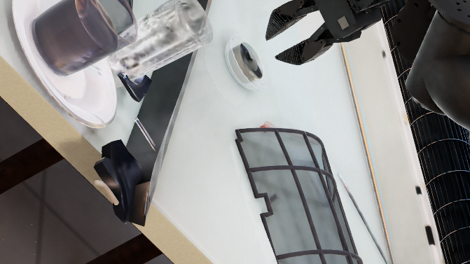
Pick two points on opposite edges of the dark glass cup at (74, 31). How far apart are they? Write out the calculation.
Actual size ≈ 12.0 cm
Endpoints: (38, 51), (128, 3)
Size in the image = sqrt((128 - 38)^2 + (51 - 3)^2) = 102 px
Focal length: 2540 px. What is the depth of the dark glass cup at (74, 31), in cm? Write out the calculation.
Depth = focal length * actual size / size in the image = 2540 * 12.0 / 102 = 298.8 cm
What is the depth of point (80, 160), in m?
2.883
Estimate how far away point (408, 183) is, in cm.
355.7
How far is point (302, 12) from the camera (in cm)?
328.8
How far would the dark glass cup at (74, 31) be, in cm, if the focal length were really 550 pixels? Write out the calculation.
Depth = focal length * actual size / size in the image = 550 * 12.0 / 102 = 64.7 cm
